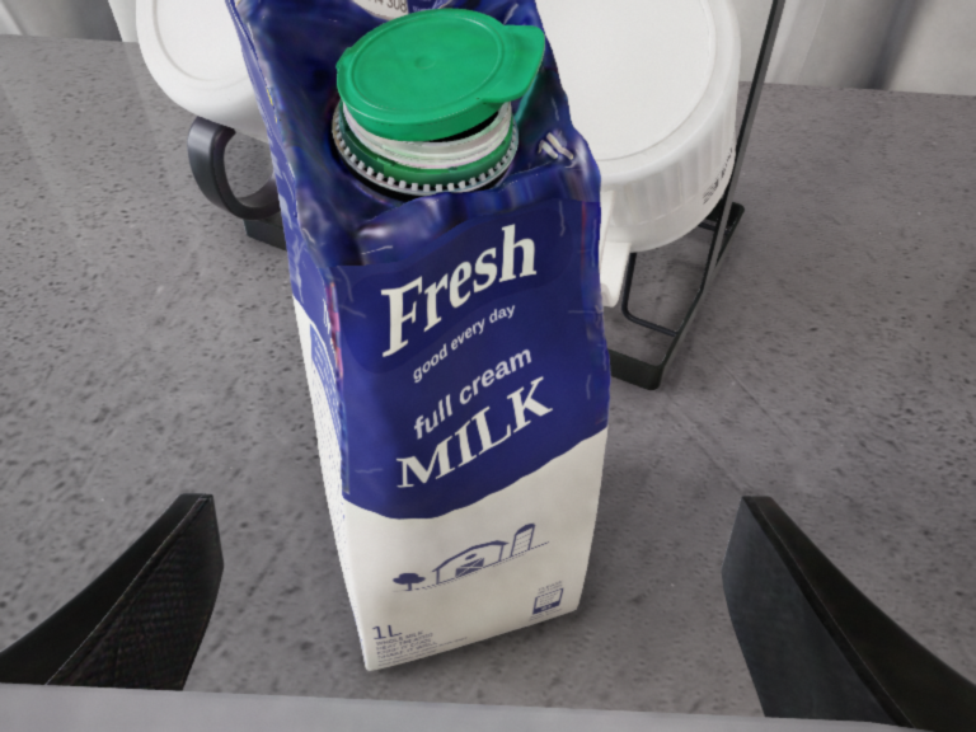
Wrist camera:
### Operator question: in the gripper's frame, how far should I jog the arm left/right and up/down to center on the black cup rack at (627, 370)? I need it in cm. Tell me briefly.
Move 6.2 cm to the right and 7.0 cm down.

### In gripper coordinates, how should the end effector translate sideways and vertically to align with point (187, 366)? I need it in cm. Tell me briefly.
Shift 12.8 cm to the left and 7.3 cm down.

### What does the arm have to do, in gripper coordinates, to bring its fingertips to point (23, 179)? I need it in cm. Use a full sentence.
Go 25.3 cm to the left, 3.4 cm down and 31.5 cm forward.

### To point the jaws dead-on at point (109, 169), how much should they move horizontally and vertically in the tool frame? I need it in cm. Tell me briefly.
It's 20.9 cm to the left and 3.1 cm down.

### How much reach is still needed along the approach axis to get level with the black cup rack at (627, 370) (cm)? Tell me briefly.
Around 17.5 cm forward.

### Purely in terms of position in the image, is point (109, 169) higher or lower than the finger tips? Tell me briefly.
Point (109, 169) is higher in the image.

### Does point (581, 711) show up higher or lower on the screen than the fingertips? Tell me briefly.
In the 2D image, point (581, 711) appears lower than the fingertips.

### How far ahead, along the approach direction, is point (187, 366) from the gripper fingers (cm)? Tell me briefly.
18.3 cm.

